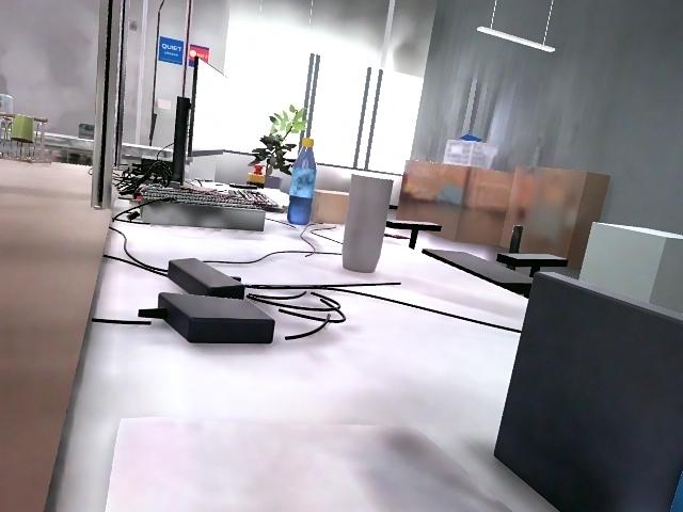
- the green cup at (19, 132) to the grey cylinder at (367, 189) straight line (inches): 62.8
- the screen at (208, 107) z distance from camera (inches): 69.1
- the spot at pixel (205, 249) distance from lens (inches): 34.9
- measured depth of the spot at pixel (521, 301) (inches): 33.0
